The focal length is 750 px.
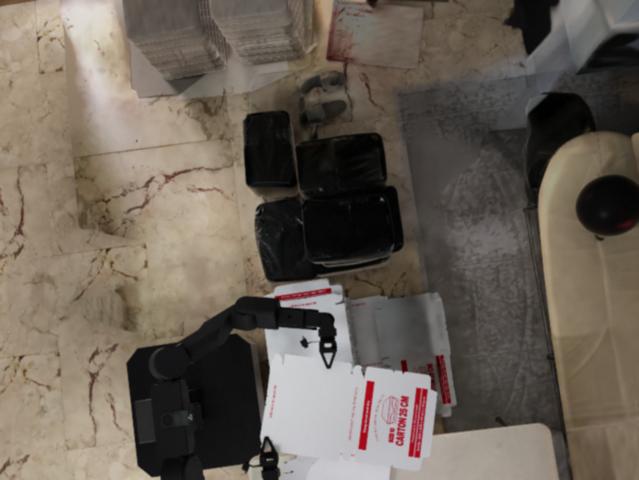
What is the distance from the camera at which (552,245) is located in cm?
339.6

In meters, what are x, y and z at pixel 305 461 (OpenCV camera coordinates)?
(-0.053, 0.859, 2.931)

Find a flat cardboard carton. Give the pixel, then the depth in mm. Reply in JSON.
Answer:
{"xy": [324, 402], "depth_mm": 2863}

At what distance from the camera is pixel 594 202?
10.493 feet

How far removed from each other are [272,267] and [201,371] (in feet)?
1.96

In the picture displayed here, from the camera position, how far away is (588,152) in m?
3.45

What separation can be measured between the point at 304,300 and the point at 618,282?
140.3 cm

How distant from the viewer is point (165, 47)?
143.16 inches

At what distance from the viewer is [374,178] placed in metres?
3.27

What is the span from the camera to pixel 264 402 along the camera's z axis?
12.308 ft

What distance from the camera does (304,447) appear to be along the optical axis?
2842 mm

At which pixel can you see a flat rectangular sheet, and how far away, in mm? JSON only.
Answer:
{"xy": [399, 38], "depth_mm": 4008}

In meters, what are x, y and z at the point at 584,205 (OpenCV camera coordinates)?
(1.138, -0.148, 3.240)

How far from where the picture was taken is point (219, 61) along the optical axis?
12.836ft

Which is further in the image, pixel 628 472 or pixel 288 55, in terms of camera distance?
pixel 288 55

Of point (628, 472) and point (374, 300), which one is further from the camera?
point (374, 300)

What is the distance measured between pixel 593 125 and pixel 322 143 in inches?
54.64

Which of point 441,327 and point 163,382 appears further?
point 441,327

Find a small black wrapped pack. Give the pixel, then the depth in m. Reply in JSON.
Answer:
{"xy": [270, 136], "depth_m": 3.756}

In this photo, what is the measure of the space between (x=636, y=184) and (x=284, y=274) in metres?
1.63
